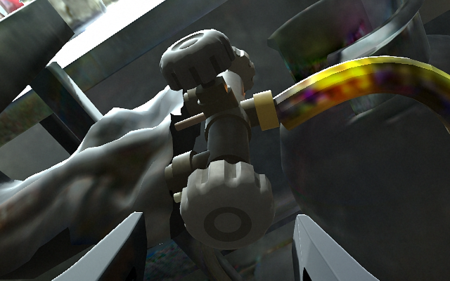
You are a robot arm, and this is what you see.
In the real world, how wide is the gas valve knob @ 216,197? A rough figure will do.
3 centimeters.
If I'm looking through this camera, how far away is the gas valve knob @ 216,197?
a) 11 centimeters b) 21 centimeters c) 15 centimeters
a)
From the camera, how far is the gas hose @ 349,84?
a) 10 centimeters b) 15 centimeters
b)
